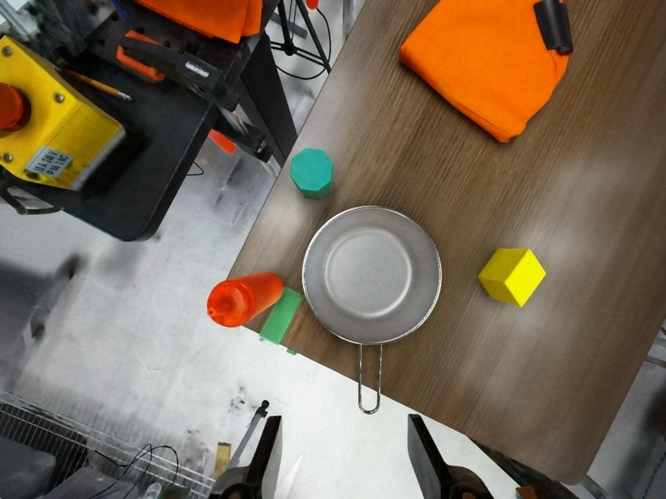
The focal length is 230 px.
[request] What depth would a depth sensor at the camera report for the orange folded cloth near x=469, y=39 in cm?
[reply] 23.1 centimeters
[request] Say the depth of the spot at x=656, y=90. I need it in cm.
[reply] 25.4 centimeters
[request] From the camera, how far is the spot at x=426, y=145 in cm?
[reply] 25.1 centimeters
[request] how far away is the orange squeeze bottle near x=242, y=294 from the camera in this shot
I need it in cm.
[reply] 15.8 centimeters
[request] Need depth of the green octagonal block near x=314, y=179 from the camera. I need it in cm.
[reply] 20.9 centimeters
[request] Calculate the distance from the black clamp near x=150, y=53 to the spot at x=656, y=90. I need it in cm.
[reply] 50.0 centimeters
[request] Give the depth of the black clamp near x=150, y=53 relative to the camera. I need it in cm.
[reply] 18.1 centimeters
